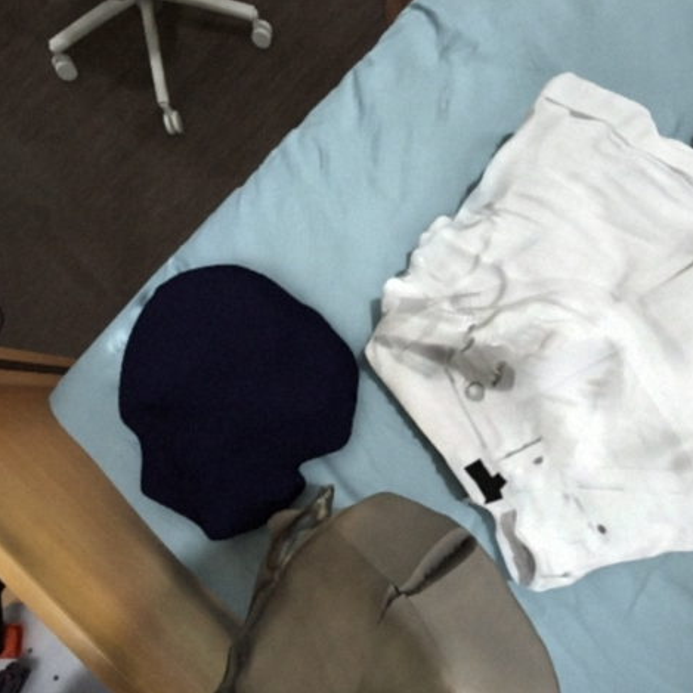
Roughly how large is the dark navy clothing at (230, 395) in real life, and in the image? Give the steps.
Actual size ≈ 26.4 cm
Opposite edges: (157, 502), (296, 299)
Apparent size = √((296 - 157)² + (502 - 299)²) = 246 px
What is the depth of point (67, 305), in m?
1.281
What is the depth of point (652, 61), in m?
0.467
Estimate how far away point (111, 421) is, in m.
0.475
